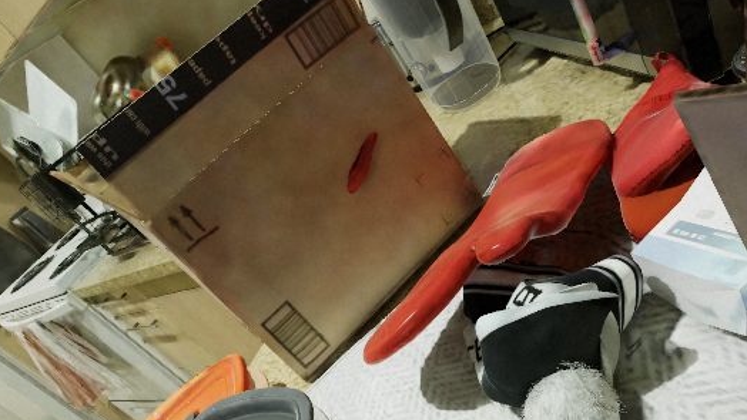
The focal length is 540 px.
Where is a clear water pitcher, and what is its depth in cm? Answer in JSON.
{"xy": [431, 40], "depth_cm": 85.2}
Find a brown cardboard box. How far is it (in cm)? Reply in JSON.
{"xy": [301, 101], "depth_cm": 54.5}
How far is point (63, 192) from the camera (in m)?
1.43
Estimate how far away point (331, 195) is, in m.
0.58
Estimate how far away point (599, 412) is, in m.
0.34
